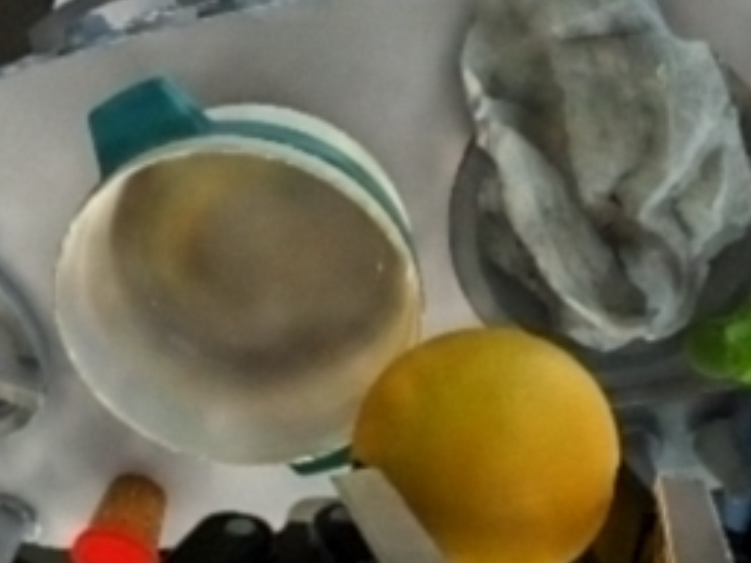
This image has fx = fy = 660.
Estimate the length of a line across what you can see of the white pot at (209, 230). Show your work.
Physical span ~ 12.1 cm
Opposite edges: (61, 240), (421, 323)
Span in pixels = sqrt((421 - 61)**2 + (323 - 240)**2) = 369 px
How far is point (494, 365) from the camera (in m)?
0.134
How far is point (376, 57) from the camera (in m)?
0.239
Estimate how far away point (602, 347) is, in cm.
30.1
